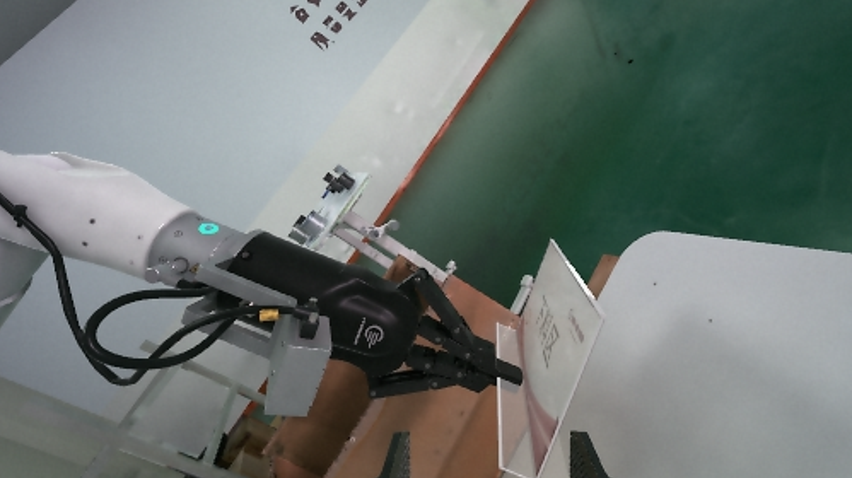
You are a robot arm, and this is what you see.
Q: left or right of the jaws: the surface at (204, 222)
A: left
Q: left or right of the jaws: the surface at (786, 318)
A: right
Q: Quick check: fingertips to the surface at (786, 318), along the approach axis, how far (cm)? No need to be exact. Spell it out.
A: twenty-four centimetres
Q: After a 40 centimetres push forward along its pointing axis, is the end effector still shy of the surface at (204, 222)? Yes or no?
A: no
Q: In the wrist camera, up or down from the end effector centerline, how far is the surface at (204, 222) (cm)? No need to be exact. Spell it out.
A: up by six centimetres
